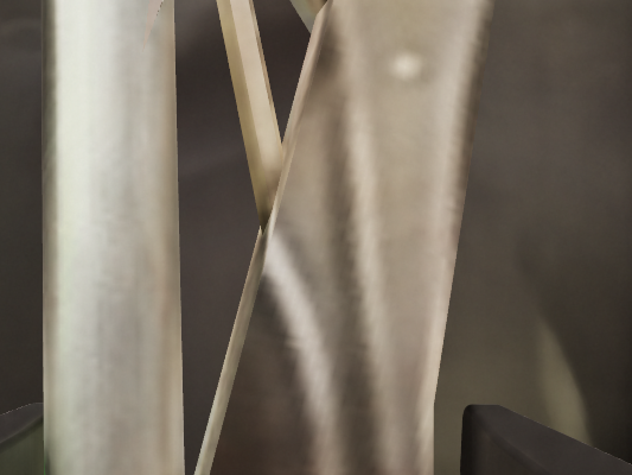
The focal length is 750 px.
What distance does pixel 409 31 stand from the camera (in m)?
0.087

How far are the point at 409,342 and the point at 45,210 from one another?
4.2 centimetres

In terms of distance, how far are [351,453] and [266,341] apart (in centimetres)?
1.5

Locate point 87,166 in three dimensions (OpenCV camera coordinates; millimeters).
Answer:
(-24, -7, 77)

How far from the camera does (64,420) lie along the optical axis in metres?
0.075

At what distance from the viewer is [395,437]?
8.1 centimetres

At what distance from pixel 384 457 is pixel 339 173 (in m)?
0.031

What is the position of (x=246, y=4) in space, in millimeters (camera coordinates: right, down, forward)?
(-8, -27, 87)

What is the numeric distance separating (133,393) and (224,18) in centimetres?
4.4

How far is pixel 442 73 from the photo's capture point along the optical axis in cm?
8.8

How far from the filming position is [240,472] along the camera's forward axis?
76 millimetres

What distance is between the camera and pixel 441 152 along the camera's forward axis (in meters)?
0.087

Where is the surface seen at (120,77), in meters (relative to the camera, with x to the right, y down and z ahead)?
(-0.021, -0.017, 0.079)

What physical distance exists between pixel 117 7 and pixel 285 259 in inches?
1.27

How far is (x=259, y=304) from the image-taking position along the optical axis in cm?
7.8

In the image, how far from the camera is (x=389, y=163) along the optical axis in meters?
0.084

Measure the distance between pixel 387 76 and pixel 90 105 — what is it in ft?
0.108

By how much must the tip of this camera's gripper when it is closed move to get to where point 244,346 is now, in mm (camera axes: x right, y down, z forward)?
(0, -14, -14)

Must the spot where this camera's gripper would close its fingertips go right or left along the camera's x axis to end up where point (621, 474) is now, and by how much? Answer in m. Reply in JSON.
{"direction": "right", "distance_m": 0.034}

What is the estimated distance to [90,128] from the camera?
0.078 metres

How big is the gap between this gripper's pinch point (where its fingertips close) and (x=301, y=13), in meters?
0.055
